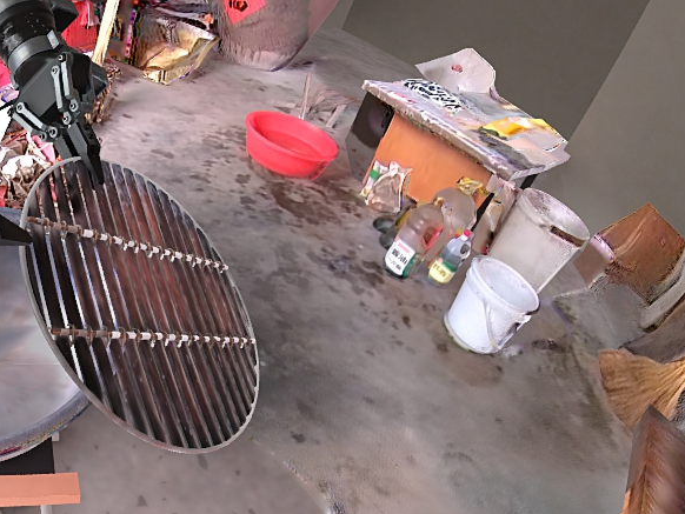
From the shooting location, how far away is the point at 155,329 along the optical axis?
1.307 feet

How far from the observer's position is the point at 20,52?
39.5 centimetres

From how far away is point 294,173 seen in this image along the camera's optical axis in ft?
6.312

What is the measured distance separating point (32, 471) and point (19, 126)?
132.9 centimetres

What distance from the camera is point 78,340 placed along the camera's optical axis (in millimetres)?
316

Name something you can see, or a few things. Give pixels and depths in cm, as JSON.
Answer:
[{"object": "white plastic bucket", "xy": [481, 325], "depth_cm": 153.6}, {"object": "small stand", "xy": [25, 479], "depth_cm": 45.0}, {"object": "red plastic basin", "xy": [274, 151], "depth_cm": 185.8}, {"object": "round metal grill rack", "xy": [66, 226], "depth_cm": 35.2}]

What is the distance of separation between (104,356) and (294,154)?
1.573 meters

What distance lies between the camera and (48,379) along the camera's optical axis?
1.823ft

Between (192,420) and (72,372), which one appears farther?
(192,420)

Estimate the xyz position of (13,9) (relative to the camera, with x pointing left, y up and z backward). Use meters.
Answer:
(0.289, 0.238, -0.388)

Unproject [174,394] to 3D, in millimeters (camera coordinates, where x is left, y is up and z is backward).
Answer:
(126, -103, -379)

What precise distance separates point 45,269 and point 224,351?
19.9 cm

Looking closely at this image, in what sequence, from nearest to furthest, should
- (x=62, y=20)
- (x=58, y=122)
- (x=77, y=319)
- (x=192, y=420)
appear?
(x=77, y=319) → (x=192, y=420) → (x=58, y=122) → (x=62, y=20)

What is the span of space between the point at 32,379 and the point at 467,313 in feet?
4.125

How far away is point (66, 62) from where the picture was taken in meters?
0.395

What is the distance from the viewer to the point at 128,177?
47.3 centimetres

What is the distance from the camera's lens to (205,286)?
50.2cm

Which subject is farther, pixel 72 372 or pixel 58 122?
pixel 58 122
